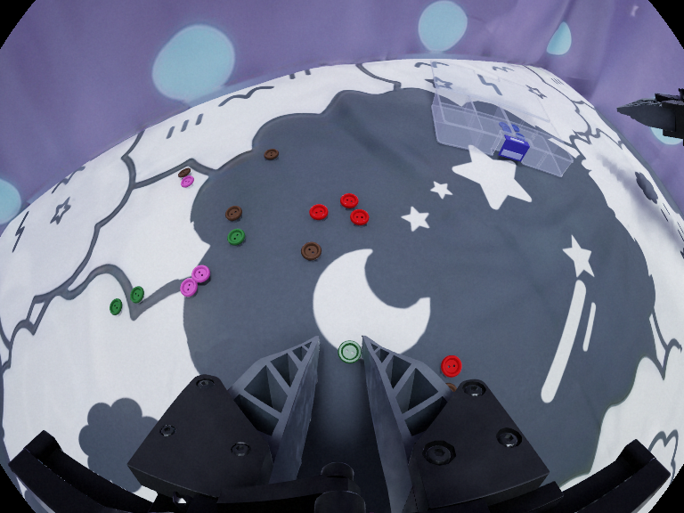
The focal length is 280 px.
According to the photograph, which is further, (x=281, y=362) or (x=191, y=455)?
(x=281, y=362)

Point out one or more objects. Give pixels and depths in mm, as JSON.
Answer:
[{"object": "clear storage box", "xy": [471, 103], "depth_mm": 200}]

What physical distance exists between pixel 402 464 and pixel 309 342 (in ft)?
0.217

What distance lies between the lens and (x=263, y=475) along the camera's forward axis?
0.034 meters

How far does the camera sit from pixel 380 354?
0.327ft

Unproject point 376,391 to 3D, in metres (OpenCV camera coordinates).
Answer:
(0.011, 0.042, 0.078)

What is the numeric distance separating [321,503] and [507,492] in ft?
0.104

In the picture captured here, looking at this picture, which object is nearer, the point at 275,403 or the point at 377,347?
the point at 275,403

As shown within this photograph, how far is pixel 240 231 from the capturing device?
0.507 ft

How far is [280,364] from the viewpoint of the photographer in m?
0.087

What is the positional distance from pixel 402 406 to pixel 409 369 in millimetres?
12

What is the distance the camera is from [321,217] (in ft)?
0.524

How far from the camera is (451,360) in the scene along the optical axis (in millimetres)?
122

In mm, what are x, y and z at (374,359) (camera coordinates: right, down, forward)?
(11, 34, 85)

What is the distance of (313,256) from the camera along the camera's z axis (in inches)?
5.81

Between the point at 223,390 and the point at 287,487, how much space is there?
0.036 meters

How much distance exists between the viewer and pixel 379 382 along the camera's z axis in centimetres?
7.3
